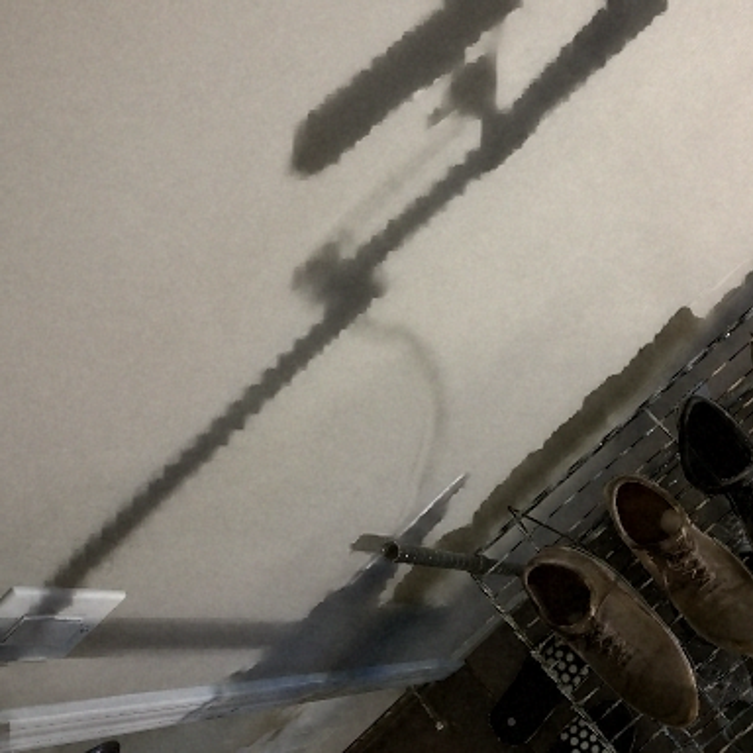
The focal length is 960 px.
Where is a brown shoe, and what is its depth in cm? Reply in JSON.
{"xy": [608, 622], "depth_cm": 119.4}
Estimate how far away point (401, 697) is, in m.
1.887
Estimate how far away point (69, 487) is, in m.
0.652
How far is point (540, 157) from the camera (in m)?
0.749
